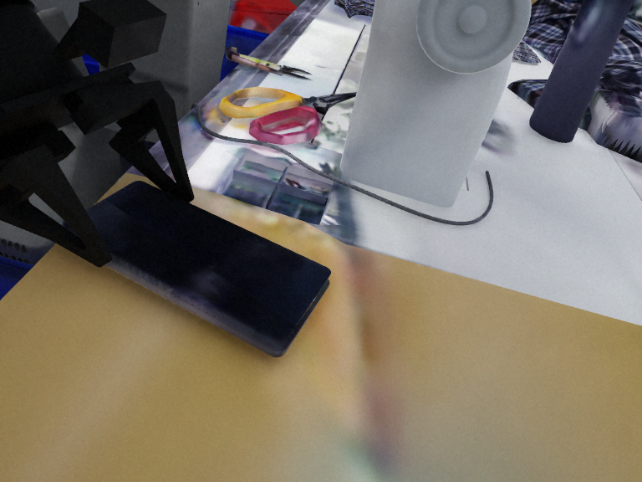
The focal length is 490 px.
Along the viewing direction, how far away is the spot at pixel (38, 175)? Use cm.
26
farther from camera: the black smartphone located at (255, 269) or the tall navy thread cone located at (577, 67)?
tall navy thread cone
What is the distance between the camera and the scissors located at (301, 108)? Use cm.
57
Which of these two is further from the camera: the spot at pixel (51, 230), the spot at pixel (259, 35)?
spot at pixel (259, 35)
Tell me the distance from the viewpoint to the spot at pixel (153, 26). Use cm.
27
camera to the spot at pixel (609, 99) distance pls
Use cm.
74
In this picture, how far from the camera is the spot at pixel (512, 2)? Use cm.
34
